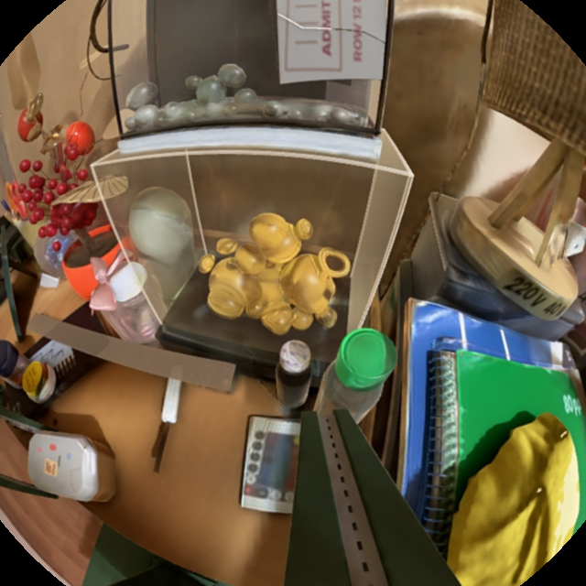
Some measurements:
**Question:** Does reaching the table lamp located at <529, 273> mean moving the hand left or right?
**Answer:** right

**Question:** you're the gripper. is the long ruler located at <165, 366> less than 320 millimetres from your fingertips? Reply YES or NO.
**Answer:** YES

**Question:** How much more must the gripper move forward for its fingers to be level with the table lamp located at <529, 273>? Give it in mm. Write numbers in words.
**Answer:** forty-seven millimetres

